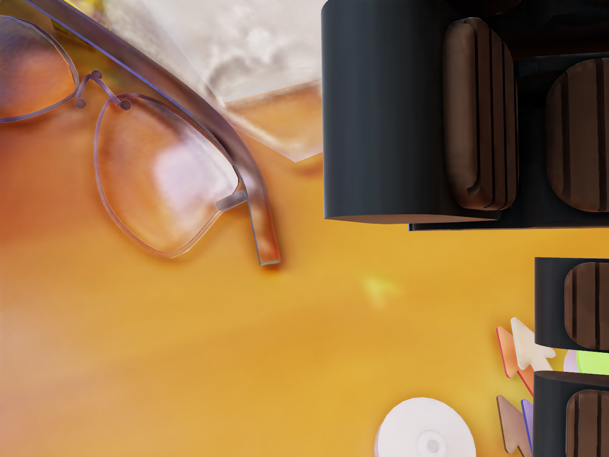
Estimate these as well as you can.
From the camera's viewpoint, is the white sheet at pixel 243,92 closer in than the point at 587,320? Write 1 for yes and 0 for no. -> 0
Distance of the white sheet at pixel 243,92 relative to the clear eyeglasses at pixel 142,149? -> 44 millimetres
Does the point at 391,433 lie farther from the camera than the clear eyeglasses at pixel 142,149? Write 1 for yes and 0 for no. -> 0
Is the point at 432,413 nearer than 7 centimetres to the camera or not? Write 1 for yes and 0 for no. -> 0
